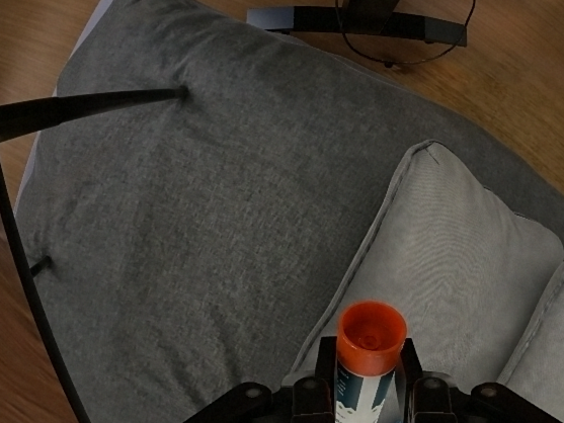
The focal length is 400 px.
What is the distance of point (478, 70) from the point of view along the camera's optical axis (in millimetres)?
1128

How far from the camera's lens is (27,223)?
0.72 metres

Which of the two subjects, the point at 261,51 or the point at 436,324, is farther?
the point at 261,51

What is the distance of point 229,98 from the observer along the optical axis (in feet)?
2.14

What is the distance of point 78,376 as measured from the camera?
2.370ft

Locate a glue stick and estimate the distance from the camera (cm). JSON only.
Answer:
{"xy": [360, 369], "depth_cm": 14.0}

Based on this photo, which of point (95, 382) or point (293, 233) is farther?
point (95, 382)

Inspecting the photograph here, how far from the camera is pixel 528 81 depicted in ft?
3.68

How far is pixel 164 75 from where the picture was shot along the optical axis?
0.68m

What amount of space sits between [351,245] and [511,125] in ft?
2.85

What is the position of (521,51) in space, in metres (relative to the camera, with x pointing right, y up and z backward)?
(0.785, 0.594, -1.115)

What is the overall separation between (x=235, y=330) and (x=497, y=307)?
0.46 meters

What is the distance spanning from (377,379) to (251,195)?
0.53 meters

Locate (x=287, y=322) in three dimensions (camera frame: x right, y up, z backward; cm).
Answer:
(0.7, -19.9, -69.3)

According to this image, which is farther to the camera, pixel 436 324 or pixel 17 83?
pixel 17 83

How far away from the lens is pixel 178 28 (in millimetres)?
689

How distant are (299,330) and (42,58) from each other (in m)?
1.27

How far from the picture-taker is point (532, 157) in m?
1.14
